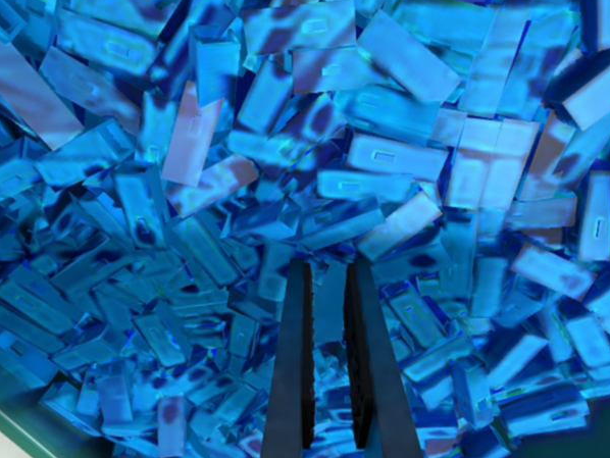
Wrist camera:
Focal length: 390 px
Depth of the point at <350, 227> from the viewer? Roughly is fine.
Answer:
0.11 m.
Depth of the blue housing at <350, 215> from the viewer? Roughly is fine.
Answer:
0.11 m.
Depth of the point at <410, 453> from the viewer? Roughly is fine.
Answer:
0.07 m.
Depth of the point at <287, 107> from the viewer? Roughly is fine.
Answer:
0.11 m.
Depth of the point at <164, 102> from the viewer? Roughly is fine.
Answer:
0.10 m.
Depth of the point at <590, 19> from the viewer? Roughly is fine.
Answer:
0.09 m.
